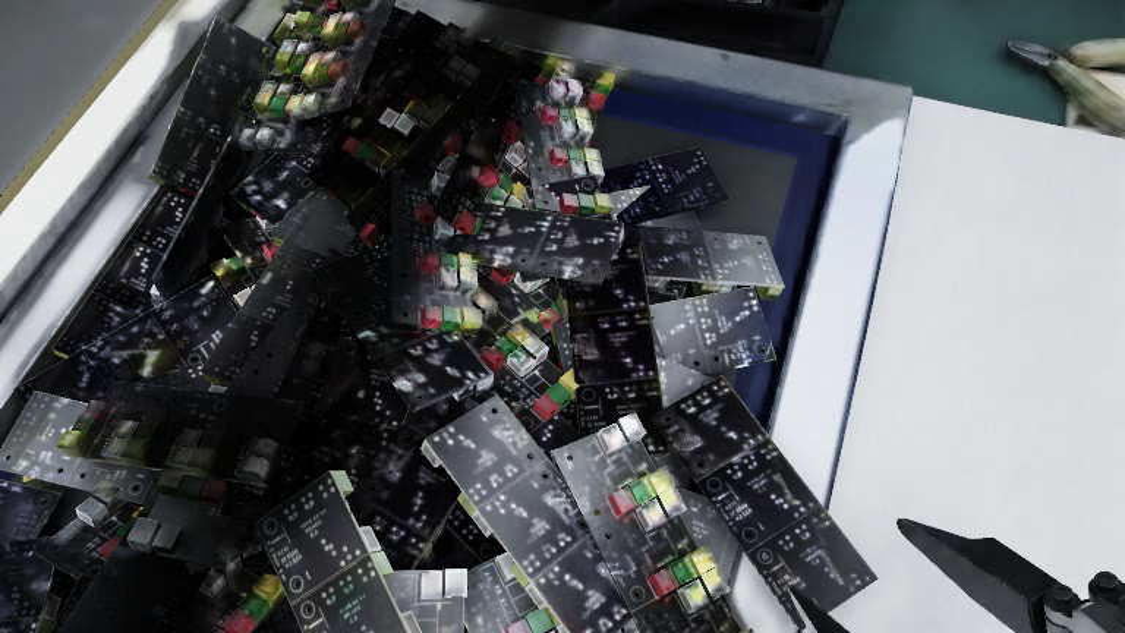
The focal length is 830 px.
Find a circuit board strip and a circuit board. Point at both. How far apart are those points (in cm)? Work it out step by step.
Circuit board strip: pixel (797, 538), depth ≈ 34.3 cm
Circuit board: pixel (325, 544), depth ≈ 31.8 cm
Gap across the image ≈ 18.7 cm
Depth gap = 34.3 - 31.8 = 2.5 cm
Total distance = √(gap across the image² + depth gap²) = √(18.7² + 2.5²) = 18.9 cm
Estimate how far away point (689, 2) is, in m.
0.514
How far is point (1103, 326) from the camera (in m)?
0.410
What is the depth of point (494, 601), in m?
0.335
